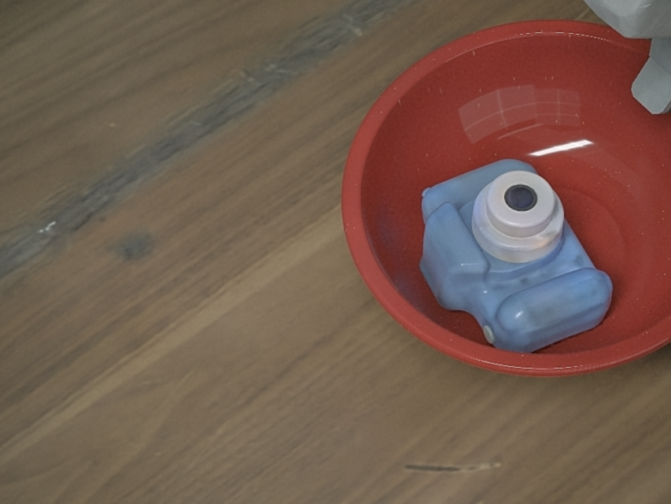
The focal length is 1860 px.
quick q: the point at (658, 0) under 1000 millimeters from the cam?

Yes

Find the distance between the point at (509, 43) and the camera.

766 millimeters

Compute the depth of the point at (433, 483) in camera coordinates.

745 millimeters

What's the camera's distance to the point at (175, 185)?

824 millimeters

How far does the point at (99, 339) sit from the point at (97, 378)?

18 millimeters

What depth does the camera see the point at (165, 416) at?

771 millimeters

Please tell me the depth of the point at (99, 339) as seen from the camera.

791 millimeters

